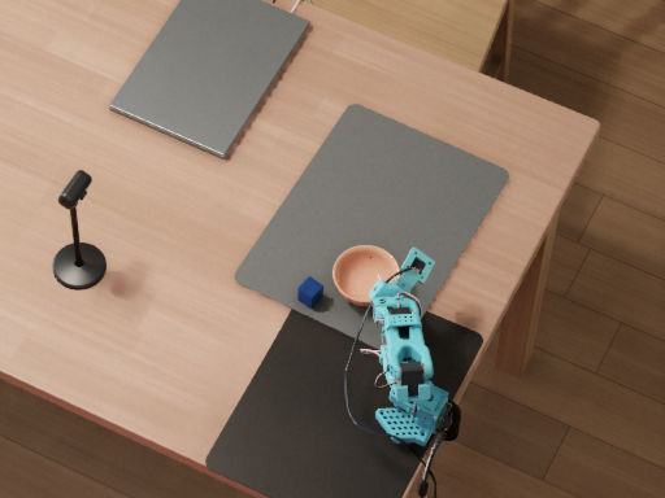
For this image, determine the depth of the blue cube located at (309, 291). -> About 12 feet.
what's the real distance the laptop located at (198, 109) to the spot at (546, 193) -> About 2 feet.
What's the camera depth reading for the laptop located at (198, 109)? -> About 13 feet.
i need the depth for the spot at (546, 193) -> About 13 feet.
how far away is the spot at (503, 366) from the camera in this shot -> About 15 feet.
